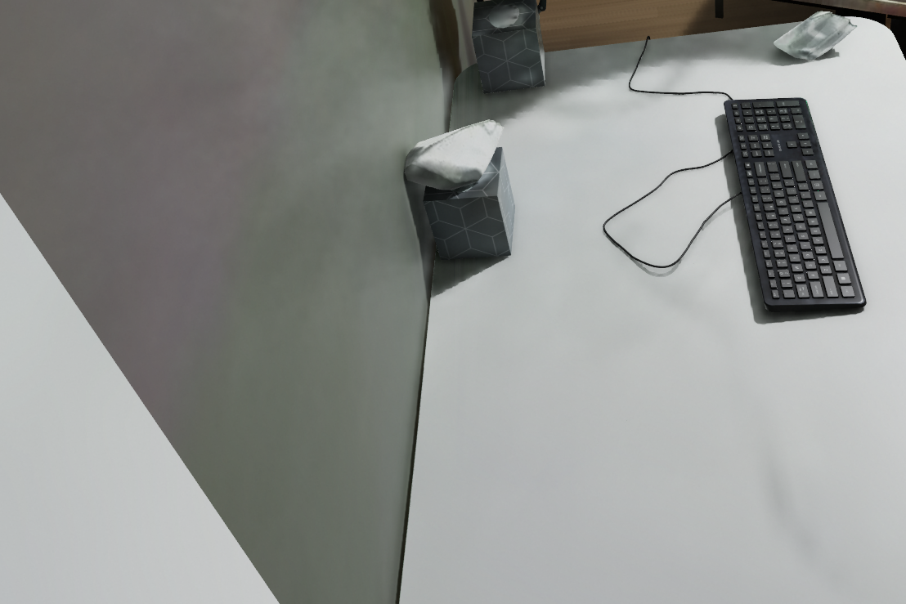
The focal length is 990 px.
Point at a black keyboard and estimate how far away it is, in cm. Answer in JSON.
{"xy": [783, 207], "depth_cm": 149.3}
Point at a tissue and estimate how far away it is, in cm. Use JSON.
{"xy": [458, 154], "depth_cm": 146.1}
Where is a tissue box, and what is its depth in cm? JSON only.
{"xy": [518, 29], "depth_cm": 176.9}
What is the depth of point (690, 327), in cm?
138.7
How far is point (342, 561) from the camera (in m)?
1.001
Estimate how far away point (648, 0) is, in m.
3.275
